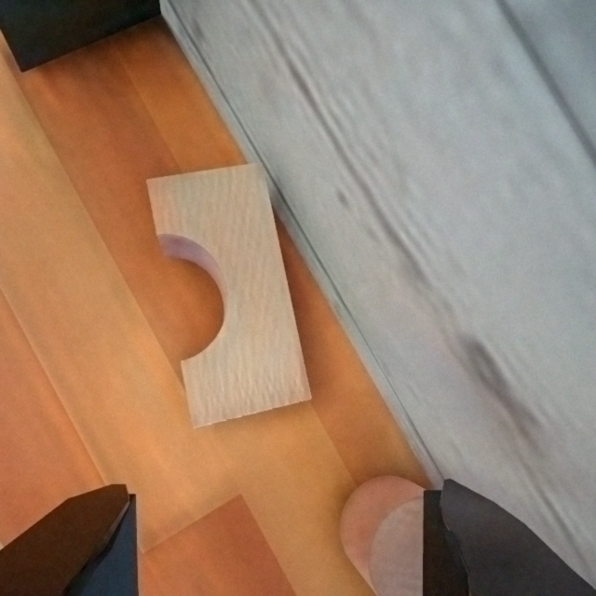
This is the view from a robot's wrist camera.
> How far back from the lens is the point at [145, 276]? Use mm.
164 millimeters
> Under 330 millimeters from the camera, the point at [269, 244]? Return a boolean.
true
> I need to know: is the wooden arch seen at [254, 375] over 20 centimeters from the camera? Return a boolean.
false
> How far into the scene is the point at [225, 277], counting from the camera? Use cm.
13.8 centimeters
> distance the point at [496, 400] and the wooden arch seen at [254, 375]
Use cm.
5.8 centimeters
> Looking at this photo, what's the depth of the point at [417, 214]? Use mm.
92 millimeters
